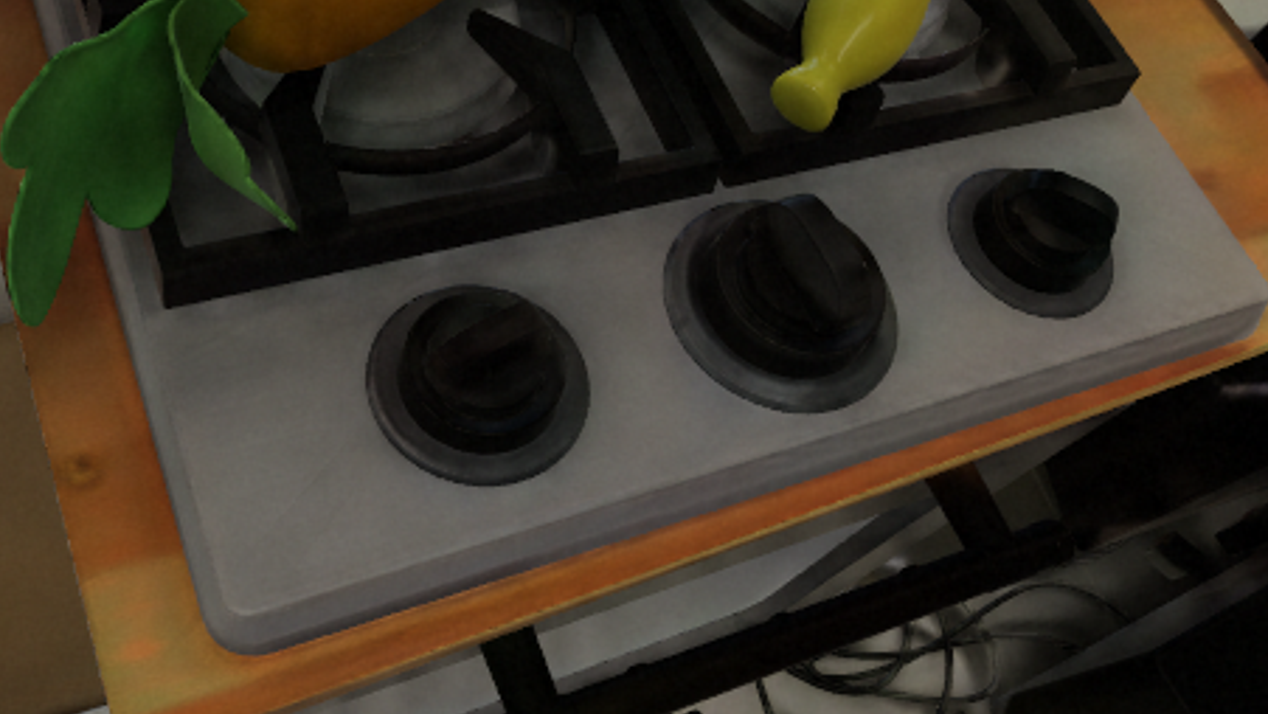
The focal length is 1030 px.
(1) Checking: how far is the stove knob seen at <490, 383> from my camera right now in centimetres?
Solution: 21.5 cm.
(2) How wide is the stove knob seen at <490, 383>, so I know how far to open the claw in centimetres?
Solution: 3.6 cm.
